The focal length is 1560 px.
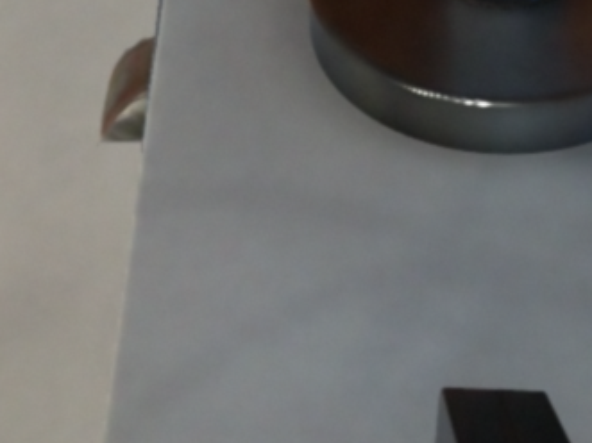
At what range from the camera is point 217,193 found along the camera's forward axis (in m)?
0.245

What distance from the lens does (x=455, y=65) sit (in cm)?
24.5

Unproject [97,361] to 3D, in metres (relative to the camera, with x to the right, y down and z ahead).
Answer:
(-0.072, 0.051, 0.564)

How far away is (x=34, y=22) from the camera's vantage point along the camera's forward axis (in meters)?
0.702

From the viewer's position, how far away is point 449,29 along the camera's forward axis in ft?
0.821

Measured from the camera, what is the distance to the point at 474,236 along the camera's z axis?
0.237 metres

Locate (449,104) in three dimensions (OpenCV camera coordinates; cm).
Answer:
(2.4, -1.8, 24.1)

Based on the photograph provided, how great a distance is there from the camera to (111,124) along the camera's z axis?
0.279m

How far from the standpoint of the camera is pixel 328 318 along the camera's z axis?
22.8 cm

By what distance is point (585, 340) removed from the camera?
0.732ft

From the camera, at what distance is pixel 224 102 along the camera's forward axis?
0.848ft

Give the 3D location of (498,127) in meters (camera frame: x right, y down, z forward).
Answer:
(0.031, -0.014, 0.243)
